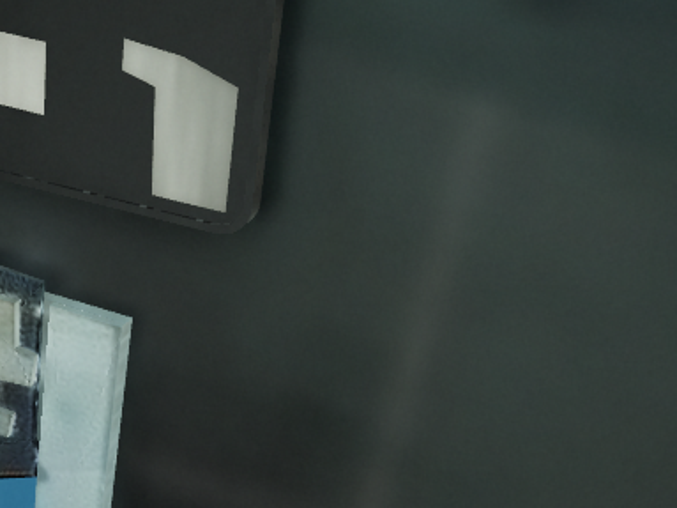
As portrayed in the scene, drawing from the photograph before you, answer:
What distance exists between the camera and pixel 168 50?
0.782 feet

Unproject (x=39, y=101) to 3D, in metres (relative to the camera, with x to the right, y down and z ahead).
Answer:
(-0.068, -0.034, 0.252)

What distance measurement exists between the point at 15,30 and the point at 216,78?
0.156 feet

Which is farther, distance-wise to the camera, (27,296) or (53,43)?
(27,296)

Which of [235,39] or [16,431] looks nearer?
[235,39]

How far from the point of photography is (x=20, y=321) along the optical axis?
277mm

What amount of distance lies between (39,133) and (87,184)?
0.051 feet

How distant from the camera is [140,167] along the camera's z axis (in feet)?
0.820

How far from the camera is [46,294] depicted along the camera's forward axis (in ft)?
0.909

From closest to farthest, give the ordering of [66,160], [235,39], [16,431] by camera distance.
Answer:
[235,39]
[66,160]
[16,431]

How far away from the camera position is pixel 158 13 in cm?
23.6

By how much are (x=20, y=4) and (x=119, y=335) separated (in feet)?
0.263

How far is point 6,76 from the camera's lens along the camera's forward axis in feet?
0.830

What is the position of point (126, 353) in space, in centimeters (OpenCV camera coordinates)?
(-5.4, 2.5, 27.7)

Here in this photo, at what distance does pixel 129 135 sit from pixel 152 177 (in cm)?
1.1

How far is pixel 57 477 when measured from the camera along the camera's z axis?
29.1cm

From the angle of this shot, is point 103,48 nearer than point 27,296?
Yes

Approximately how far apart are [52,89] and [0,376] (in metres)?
0.080

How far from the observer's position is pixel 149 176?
250mm

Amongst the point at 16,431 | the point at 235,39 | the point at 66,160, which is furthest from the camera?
the point at 16,431

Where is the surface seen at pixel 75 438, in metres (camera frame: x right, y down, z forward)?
(-0.069, 0.048, 0.285)

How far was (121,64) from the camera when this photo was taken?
24.3 cm
